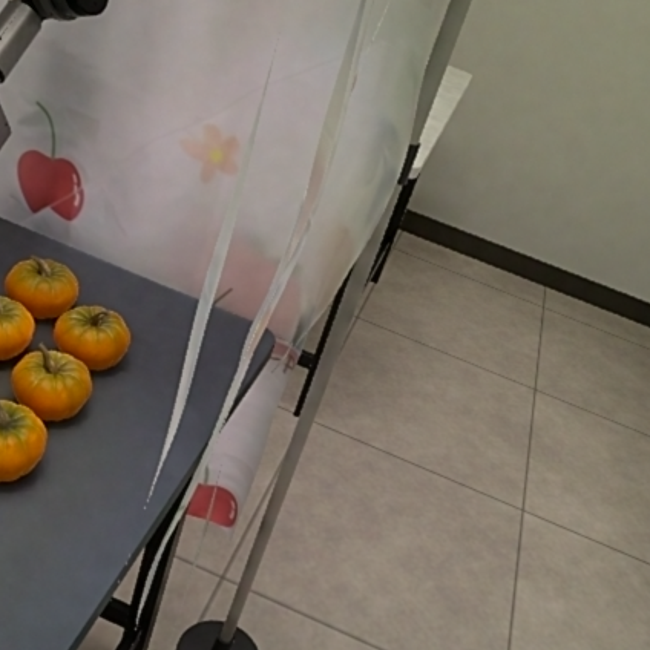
which one closer to camera, pixel x=94, y=265 or pixel x=293, y=388? Reply in plain English.
Answer:
Looking at pixel x=94, y=265 and pixel x=293, y=388, what sits nearer the lens is pixel x=94, y=265.
How far is pixel x=252, y=500 from where the picture was taken? Reply in plain English.
Answer:
The distance from the camera to pixel x=252, y=500 is 1.9 metres.
What distance is pixel x=422, y=479 from the camera at? Reply in plain English.
Answer:
The camera sees pixel x=422, y=479 at a depth of 2.1 metres.
As seen in the photo, which lies farther from the camera: pixel x=371, y=564 or pixel x=318, y=397? Reply in plain English.
Answer:
Depth comparison of pixel x=371, y=564 and pixel x=318, y=397: the farther is pixel x=371, y=564.
What's the range from the camera to pixel x=327, y=469? Reply in plain English.
Answer:
In this image, the depth of pixel x=327, y=469 is roughly 2.0 metres.
